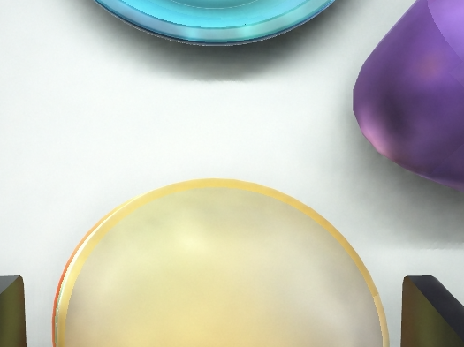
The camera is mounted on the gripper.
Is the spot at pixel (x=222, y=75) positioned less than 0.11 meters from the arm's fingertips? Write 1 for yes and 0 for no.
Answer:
1
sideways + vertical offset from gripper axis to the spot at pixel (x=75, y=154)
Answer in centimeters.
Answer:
4.2 left, then 3.0 up
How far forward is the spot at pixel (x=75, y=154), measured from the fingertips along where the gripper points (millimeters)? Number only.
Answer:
38
